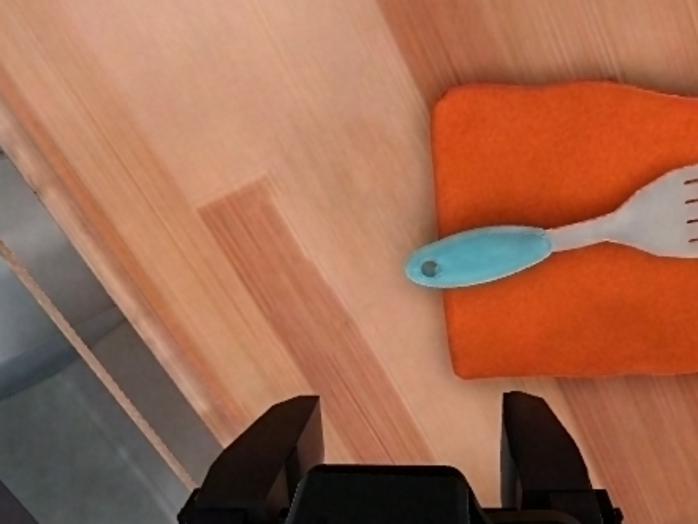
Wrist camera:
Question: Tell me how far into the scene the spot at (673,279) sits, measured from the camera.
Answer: About 20.3 centimetres

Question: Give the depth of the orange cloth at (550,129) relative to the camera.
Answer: About 19.5 centimetres

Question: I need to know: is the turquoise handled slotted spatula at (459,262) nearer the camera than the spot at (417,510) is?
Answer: No

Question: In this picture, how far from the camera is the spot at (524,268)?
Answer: About 20.3 centimetres

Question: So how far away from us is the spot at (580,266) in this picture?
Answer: About 20.8 centimetres

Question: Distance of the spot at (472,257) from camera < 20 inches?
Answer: Yes

